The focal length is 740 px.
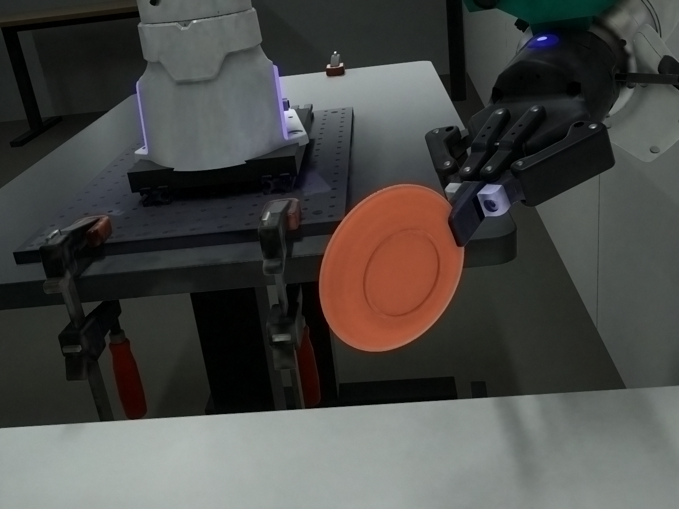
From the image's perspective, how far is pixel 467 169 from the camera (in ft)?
1.461

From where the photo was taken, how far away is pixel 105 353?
81.85 inches

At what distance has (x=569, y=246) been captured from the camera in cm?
214.4

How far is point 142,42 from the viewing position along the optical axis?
0.725 m

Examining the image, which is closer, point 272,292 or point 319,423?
point 319,423

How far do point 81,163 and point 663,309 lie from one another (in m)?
1.030

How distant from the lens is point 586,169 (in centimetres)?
43.0

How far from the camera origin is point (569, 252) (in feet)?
7.081

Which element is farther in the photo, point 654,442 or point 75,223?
point 75,223

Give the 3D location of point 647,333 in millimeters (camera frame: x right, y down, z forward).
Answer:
(609, 157, 1470)

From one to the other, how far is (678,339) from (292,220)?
0.920m

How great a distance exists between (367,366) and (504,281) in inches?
22.47

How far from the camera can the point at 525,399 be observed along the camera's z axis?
0.594 meters

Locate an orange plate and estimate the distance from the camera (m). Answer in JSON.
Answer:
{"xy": [398, 247], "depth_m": 0.403}

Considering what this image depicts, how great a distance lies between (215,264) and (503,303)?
61.46 inches

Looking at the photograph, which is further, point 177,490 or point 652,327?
point 652,327

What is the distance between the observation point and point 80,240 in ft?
2.114

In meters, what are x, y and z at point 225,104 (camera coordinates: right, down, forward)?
(-0.111, -0.146, 0.722)
